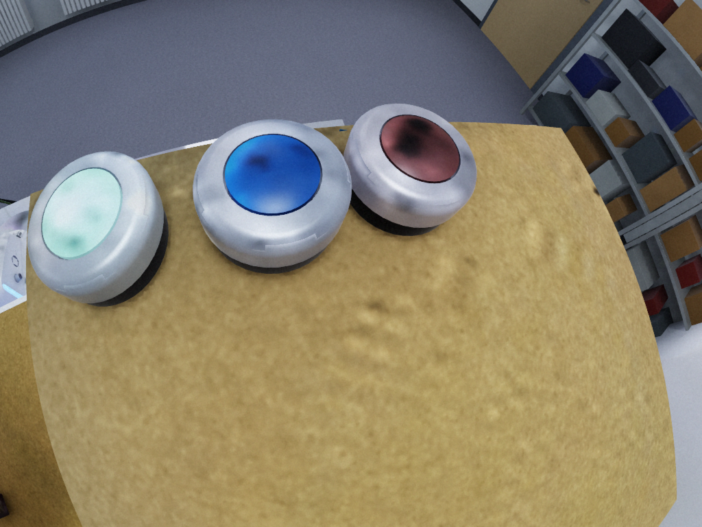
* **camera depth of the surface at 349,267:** 16.9 centimeters
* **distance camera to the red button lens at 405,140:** 15.5 centimeters
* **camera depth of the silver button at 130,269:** 11.7 centimeters
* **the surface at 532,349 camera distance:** 17.8 centimeters
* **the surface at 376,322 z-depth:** 16.3 centimeters
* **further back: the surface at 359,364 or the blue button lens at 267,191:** the surface at 359,364
